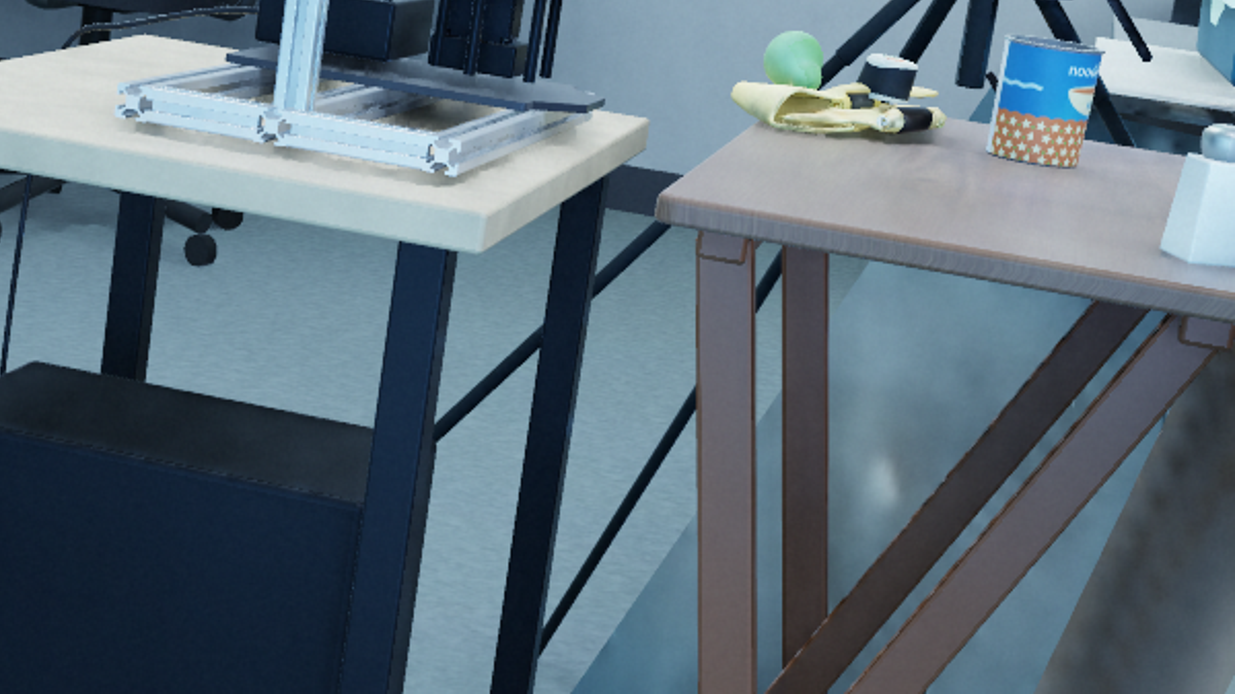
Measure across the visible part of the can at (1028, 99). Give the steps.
Physical size ≈ 6.2 cm
Edges: (996, 94), (1090, 109)
Size in pixels = sqrt((1090 - 996)^2 + (109 - 94)^2) = 95 px
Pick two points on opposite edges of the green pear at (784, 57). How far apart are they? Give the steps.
Physical size ≈ 4.1 cm
Edges: (764, 55), (822, 62)
Size in pixels = sqrt((822 - 764)^2 + (62 - 55)^2) = 58 px
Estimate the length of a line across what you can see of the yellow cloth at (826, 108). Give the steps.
Physical size ≈ 13.7 cm
Edges: (741, 107), (940, 111)
Size in pixels = sqrt((940 - 741)^2 + (111 - 107)^2) = 199 px
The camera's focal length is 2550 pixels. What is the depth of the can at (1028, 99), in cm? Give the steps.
Distance from the camera = focal length * physical size / size in pixels = 2550 * 6.2 / 95 = 166.4 cm
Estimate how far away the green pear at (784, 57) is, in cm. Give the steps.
Distance from the camera = focal length * physical size / size in pixels = 2550 * 4.1 / 58 = 180.3 cm
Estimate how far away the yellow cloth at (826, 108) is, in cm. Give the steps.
Distance from the camera = focal length * physical size / size in pixels = 2550 * 13.7 / 199 = 175.6 cm
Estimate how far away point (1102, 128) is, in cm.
204.6
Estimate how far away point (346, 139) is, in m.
1.433
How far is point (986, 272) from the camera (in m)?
1.314
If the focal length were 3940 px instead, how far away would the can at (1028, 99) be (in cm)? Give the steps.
Distance from the camera = focal length * physical size / size in pixels = 3940 * 6.2 / 95 = 257.1 cm
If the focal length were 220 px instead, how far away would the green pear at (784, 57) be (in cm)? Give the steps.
Distance from the camera = focal length * physical size / size in pixels = 220 * 4.1 / 58 = 15.6 cm
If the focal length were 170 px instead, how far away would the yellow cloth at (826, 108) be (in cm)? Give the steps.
Distance from the camera = focal length * physical size / size in pixels = 170 * 13.7 / 199 = 11.7 cm
